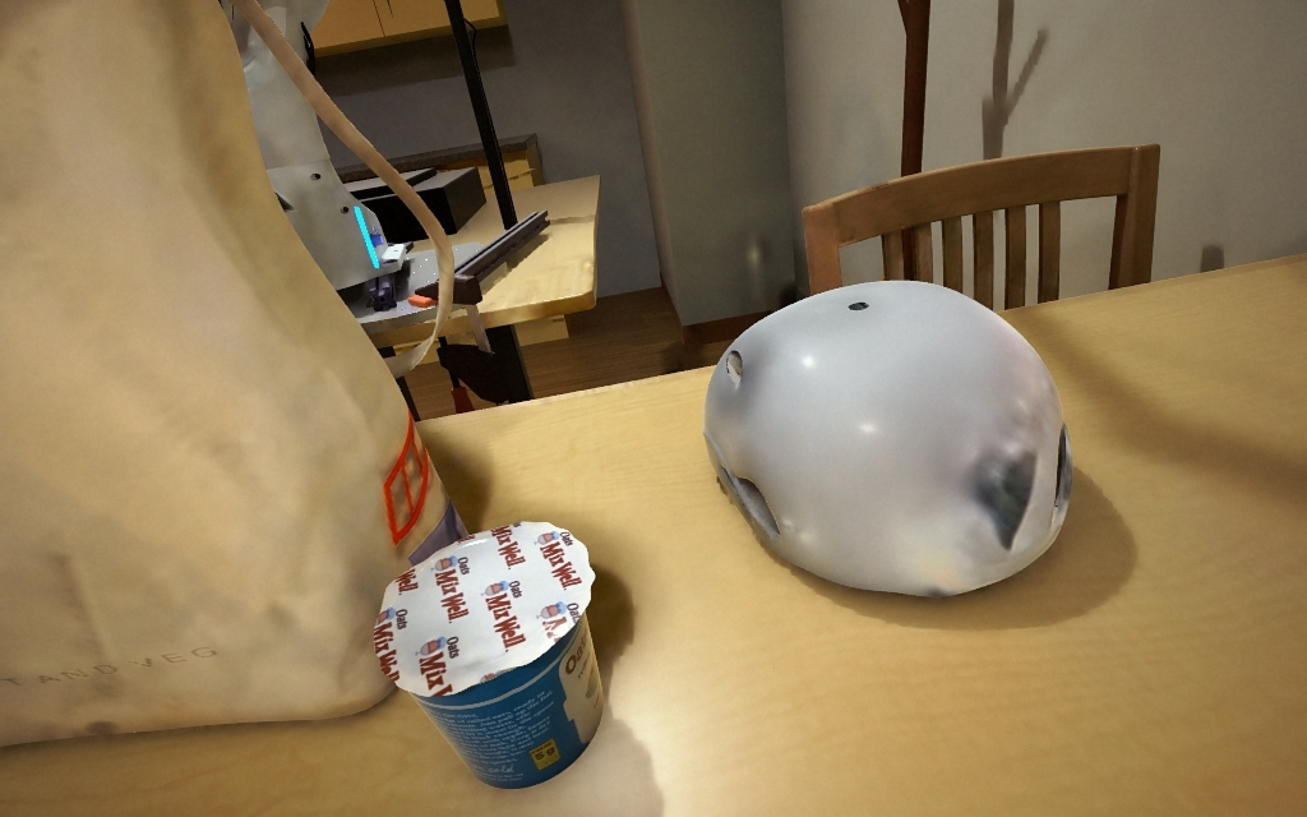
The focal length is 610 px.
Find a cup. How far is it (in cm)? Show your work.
Location: (452, 642)
Edge pixels: (380, 665), (594, 649)
Size in pixels = sqrt((594 - 380)^2 + (665 - 649)^2) = 215 px
Real size: about 9.0 cm
Distance = focal length * real size / size in pixels = 610 * 9.0 / 215 = 25.5 cm
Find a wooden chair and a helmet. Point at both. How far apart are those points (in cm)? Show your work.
Wooden chair: at (945, 199), depth: about 81.4 cm
Helmet: at (876, 398), depth: about 32.5 cm
Offset across the image: about 38.2 cm
Depth offset = 81.4 - 32.5 = 48.9 cm
Straight-line distance = sqrt(offset across the image^2 + depth offset^2) = sqrt(38.2^2 + 48.9^2) = 62.1 cm
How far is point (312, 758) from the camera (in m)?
0.306
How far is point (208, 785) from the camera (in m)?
0.302
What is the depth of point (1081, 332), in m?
0.579
